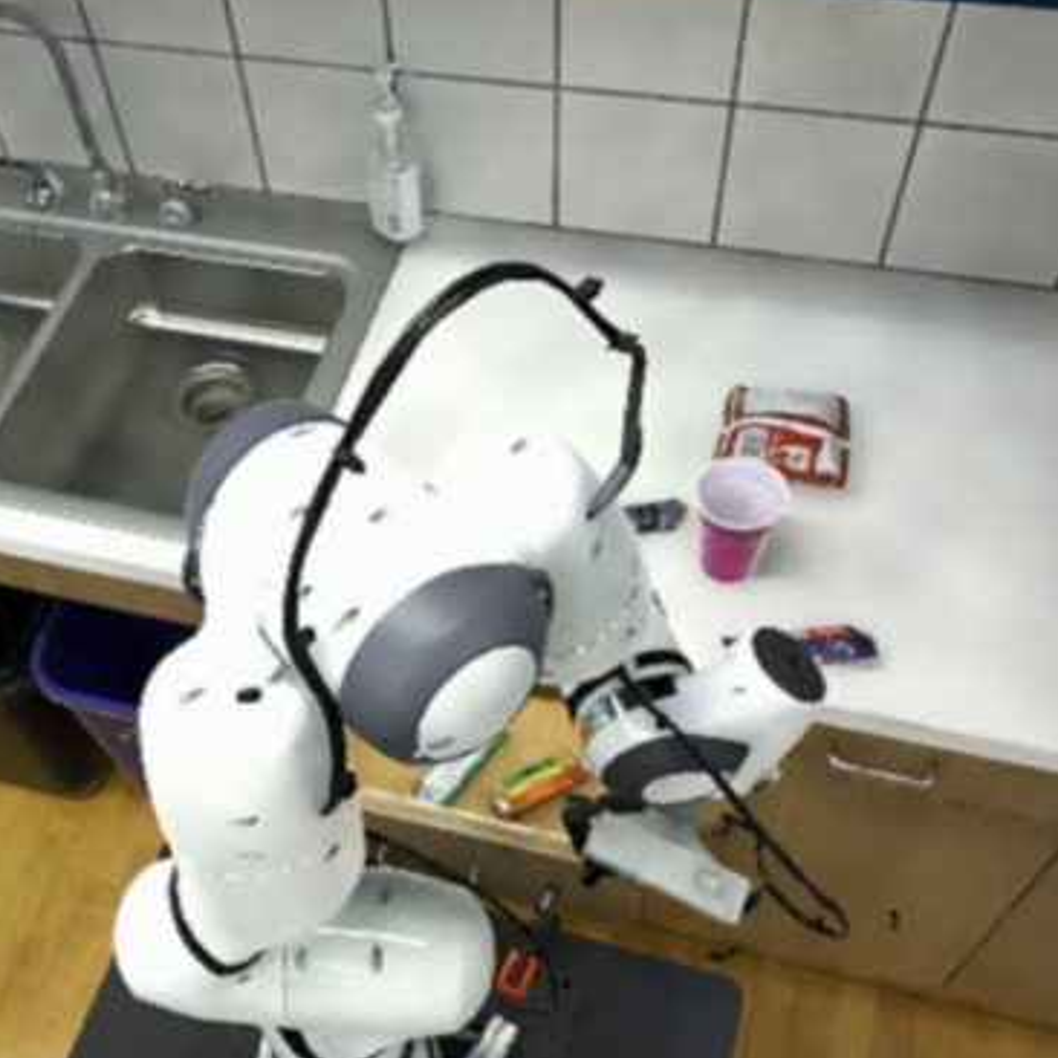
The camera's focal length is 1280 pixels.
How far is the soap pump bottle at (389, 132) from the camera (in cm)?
162.0
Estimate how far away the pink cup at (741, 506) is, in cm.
133.1
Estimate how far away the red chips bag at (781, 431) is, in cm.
138.2
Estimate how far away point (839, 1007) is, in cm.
195.4
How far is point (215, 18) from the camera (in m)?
1.560
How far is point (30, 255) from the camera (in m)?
1.818
